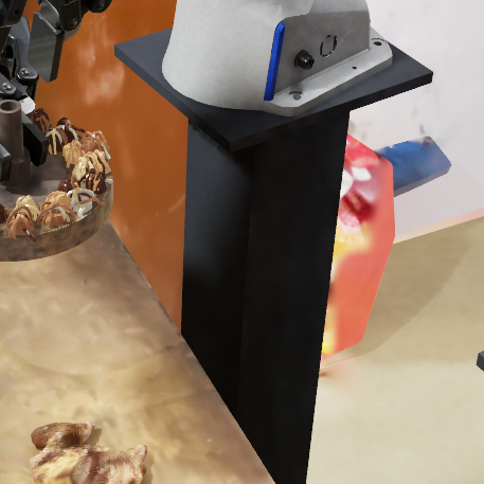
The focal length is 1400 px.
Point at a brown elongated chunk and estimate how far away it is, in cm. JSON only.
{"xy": [67, 433], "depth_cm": 94.1}
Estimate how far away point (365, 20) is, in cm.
131.7
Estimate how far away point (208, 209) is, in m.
1.438
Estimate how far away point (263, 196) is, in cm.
136.3
